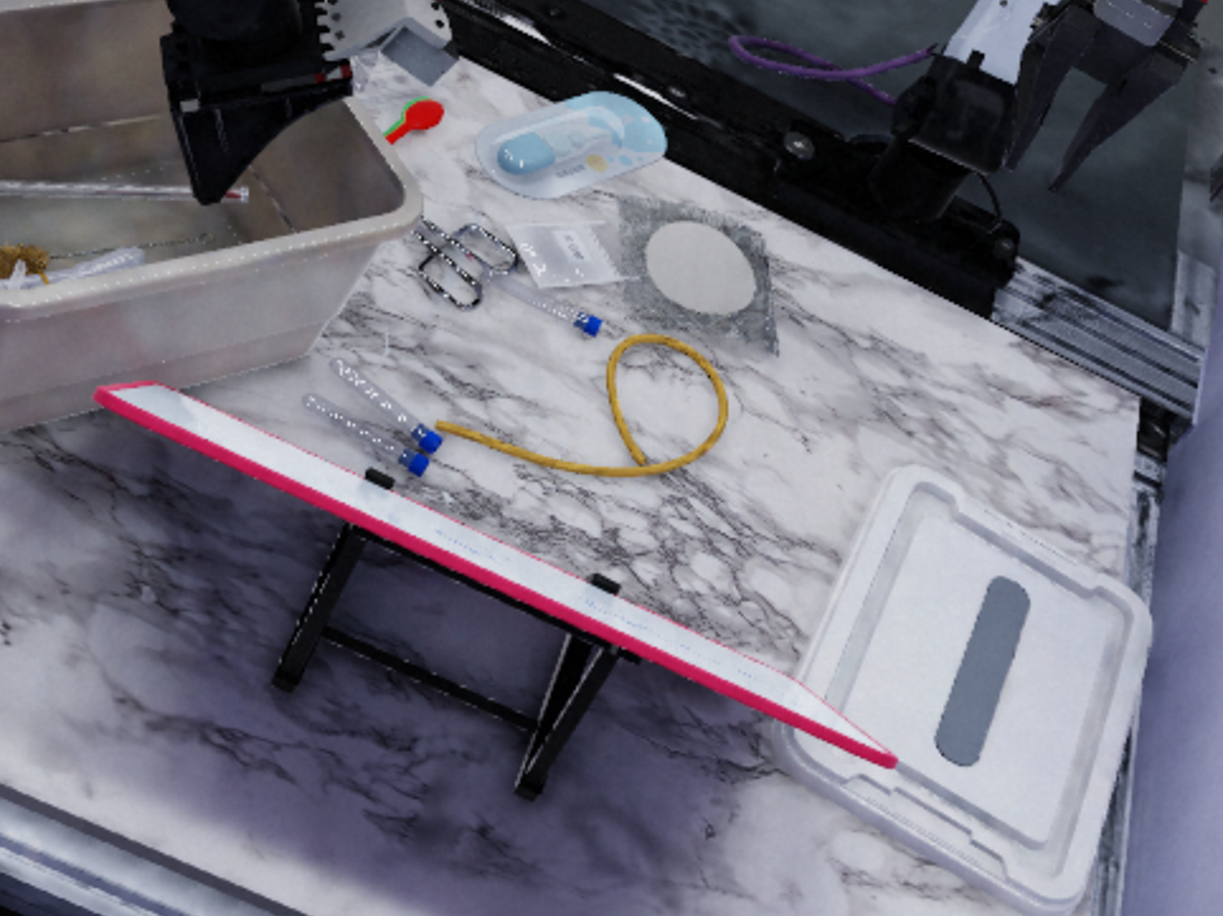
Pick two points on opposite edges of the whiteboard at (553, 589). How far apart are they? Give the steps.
True size ≈ 41.9 cm
Opposite edges: (111, 385), (875, 738)
Size in pixels = sqrt((875 - 111)^2 + (738 - 385)^2) = 842 px
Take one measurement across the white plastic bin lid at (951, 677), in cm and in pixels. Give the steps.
True size ≈ 21.7 cm
Opposite edges: (824, 602), (1116, 774)
Size in pixels = sqrt((1116 - 824)^2 + (774 - 602)^2) = 339 px
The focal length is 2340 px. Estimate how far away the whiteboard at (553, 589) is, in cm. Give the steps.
Distance from the camera = focal length * true size / size in pixels = 2340 * 41.9 / 842 = 116.4 cm
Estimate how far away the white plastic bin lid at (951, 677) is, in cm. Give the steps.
Distance from the camera = focal length * true size / size in pixels = 2340 * 21.7 / 339 = 149.8 cm
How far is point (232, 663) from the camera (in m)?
1.282
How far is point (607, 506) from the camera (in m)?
1.481
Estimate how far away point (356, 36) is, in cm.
128.6
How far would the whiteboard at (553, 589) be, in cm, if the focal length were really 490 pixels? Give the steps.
Distance from the camera = focal length * true size / size in pixels = 490 * 41.9 / 842 = 24.4 cm
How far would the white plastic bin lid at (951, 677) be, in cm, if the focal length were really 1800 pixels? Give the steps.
Distance from the camera = focal length * true size / size in pixels = 1800 * 21.7 / 339 = 115.2 cm
